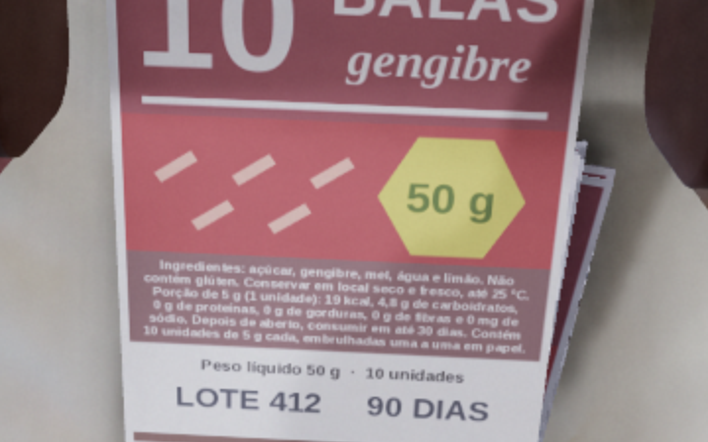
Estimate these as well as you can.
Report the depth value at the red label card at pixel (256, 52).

6.2 inches

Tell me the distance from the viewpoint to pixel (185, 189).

6.5 inches

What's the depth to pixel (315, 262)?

6.7 inches

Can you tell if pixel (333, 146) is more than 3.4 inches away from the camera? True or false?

True

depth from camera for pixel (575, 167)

6.5 inches

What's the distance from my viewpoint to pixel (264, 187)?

6.5 inches

